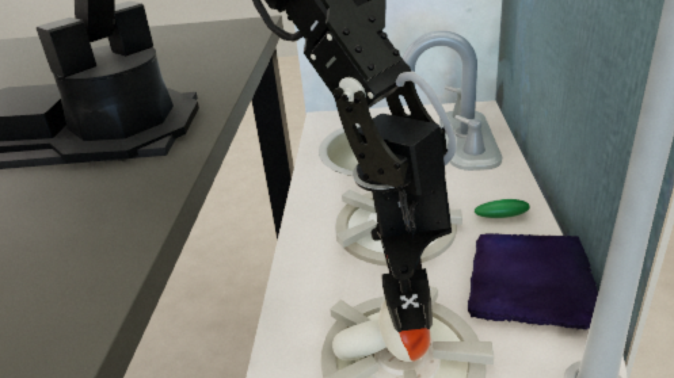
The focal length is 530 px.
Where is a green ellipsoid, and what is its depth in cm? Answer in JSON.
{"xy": [510, 206], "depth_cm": 55.3}
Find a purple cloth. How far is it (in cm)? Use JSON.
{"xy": [540, 278], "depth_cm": 46.0}
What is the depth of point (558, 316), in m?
0.429
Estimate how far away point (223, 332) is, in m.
1.255
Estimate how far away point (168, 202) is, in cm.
44.0
